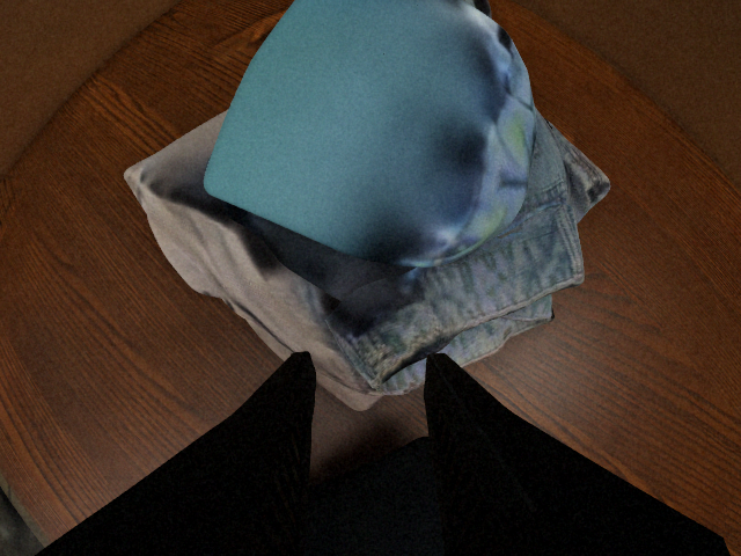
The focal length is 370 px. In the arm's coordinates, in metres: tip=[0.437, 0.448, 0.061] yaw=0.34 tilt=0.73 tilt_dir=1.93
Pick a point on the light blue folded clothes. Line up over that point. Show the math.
Light blue folded clothes: pixel (366, 158)
Spot straight below the gripper: (368, 365)
Gap right in the picture ≈ 0.001 m
Gap up in the picture ≈ 0.098 m
Picture right, in the arm's axes = (cos(yaw), sin(yaw)) = (cos(0.34), sin(0.34)) = (0.943, 0.333)
Picture up, in the arm's axes = (-sin(yaw), cos(yaw)) = (-0.333, 0.943)
Move = gap right × picture right + gap up × picture up = 0.001 × (0.943, 0.333) + 0.098 × (-0.333, 0.943) = (-0.032, 0.093) m
Target = tip + move = (0.437, 0.448) + (-0.032, 0.093) = (0.405, 0.541) m
Distance to move = √((-0.032)² + 0.093²) = 0.098 m
Lined up already (within 0.02 m)? 0.098 ≥ 0.02, so no
